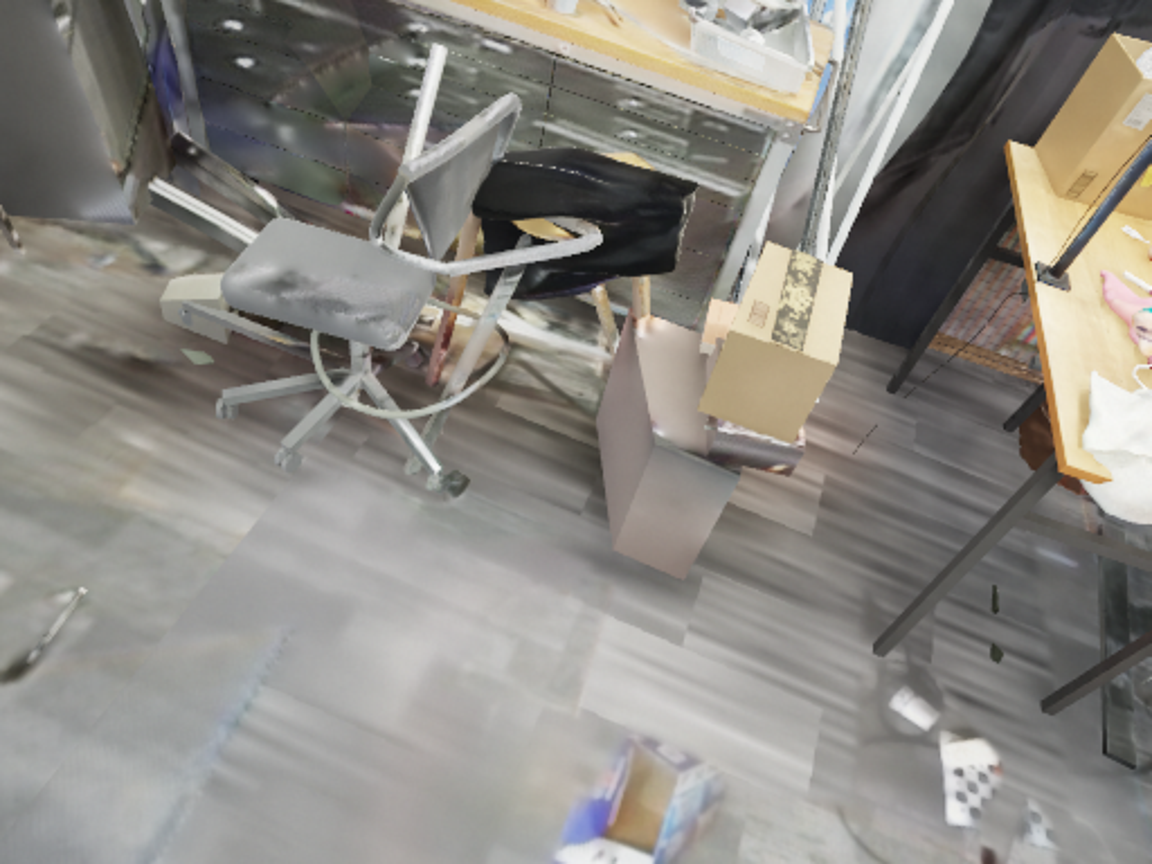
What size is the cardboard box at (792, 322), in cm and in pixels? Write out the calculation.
Actual size ≈ 40.8 cm
Edges: (749, 429), (819, 258)
Apparent size = sqrt((819 - 749)^2 + (429 - 258)^2) = 185 px
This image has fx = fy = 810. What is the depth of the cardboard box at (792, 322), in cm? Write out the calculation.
Distance = focal length * actual size / apparent size = 810 * 40.8 / 185 = 178.6 cm
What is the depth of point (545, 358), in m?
2.601
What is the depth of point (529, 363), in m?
2.576
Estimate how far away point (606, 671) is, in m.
1.954
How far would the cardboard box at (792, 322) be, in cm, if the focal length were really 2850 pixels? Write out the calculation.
Distance = focal length * actual size / apparent size = 2850 * 40.8 / 185 = 628.5 cm
